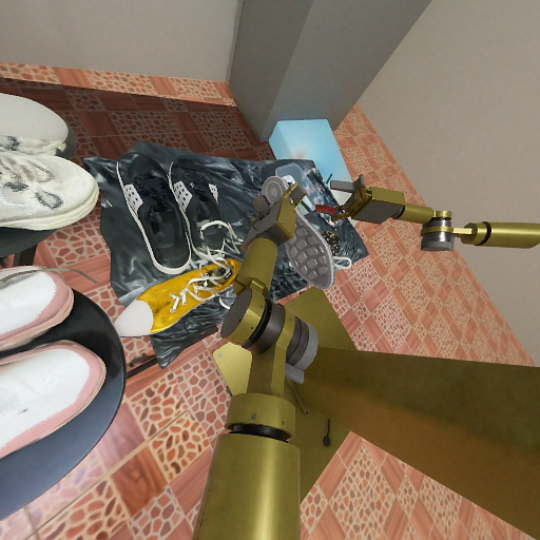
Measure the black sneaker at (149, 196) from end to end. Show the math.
Real size ≈ 32.7 cm
Opposite edges: (131, 152), (181, 272)
Size in the image = √((181 − 131)² + (272 − 152)²) = 130 px
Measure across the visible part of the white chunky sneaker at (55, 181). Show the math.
Real size ≈ 13.1 cm
Opposite edges: (55, 156), (55, 228)
Size in the image = 228 − 156 = 72 px
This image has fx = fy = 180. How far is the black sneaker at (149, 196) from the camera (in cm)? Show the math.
Depth = focal length × real size ÷ size in the image = 180 × 32.7 ÷ 130 = 45.3 cm
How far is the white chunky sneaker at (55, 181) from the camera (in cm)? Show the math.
Depth = focal length × real size ÷ size in the image = 180 × 13.1 ÷ 72 = 32.8 cm
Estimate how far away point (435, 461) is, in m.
0.28
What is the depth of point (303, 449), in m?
0.58
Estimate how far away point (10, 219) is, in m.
0.31
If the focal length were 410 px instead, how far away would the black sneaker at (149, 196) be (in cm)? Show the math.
Depth = focal length × real size ÷ size in the image = 410 × 32.7 ÷ 130 = 103.1 cm
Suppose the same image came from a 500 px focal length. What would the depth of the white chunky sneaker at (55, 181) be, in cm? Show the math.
Depth = focal length × real size ÷ size in the image = 500 × 13.1 ÷ 72 = 91.0 cm
